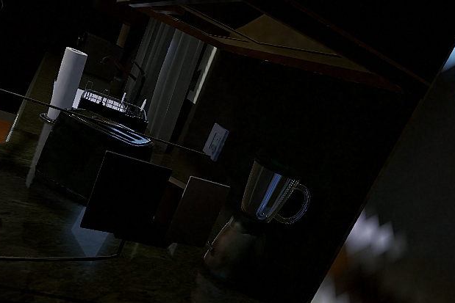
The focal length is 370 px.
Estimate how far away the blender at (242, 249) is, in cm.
84.8
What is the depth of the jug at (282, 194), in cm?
77.4
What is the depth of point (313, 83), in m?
0.912
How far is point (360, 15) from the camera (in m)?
0.542
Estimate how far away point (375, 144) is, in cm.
70.4
